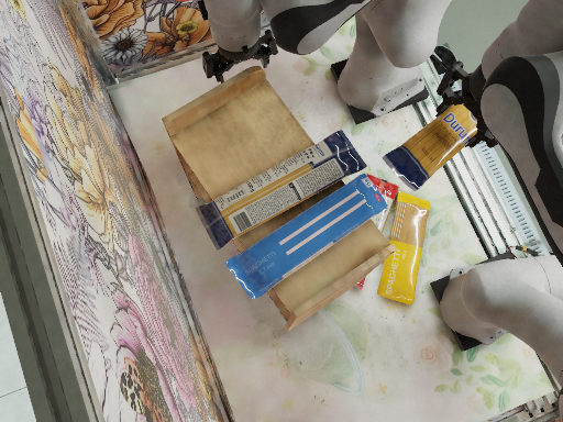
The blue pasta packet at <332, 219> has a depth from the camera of nine hundred twenty-six millimetres.
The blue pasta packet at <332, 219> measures seventy-one millimetres across.
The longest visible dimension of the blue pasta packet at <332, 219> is two hundred eighty millimetres.
